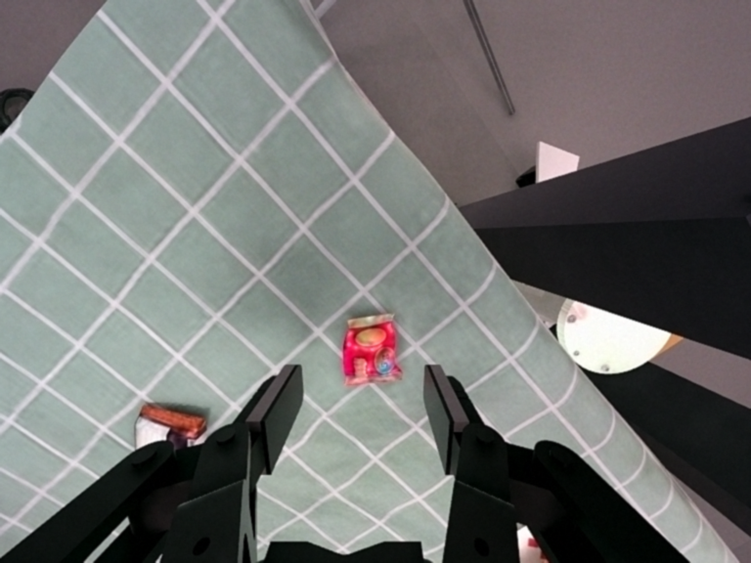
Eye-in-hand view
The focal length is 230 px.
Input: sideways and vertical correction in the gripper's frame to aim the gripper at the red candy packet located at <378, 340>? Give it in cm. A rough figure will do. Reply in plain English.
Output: Aligning the claw with the red candy packet located at <378, 340> in the gripper's frame takes 1cm to the right and 1cm up.
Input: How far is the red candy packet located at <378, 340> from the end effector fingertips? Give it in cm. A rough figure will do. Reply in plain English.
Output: From the end effector fingertips to the red candy packet located at <378, 340> it is 3cm.
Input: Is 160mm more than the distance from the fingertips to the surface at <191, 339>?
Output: yes
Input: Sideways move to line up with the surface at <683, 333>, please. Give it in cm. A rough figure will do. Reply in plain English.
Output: With respect to the gripper tips, the lateral displacement of the surface at <683, 333> is 30cm to the right.
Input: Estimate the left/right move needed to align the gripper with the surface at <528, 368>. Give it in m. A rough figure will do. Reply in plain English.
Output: Relative to the jaws, the side-to-side position of the surface at <528, 368> is 0.10m to the right.
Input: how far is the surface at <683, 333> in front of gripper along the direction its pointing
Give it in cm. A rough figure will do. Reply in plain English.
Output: The fingertips would come level with the surface at <683, 333> after a forward move of 11cm.
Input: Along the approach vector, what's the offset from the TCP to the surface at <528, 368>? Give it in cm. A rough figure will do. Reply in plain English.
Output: Looking down the gripper's axis, the fingertips are behind the surface at <528, 368> by 3cm.
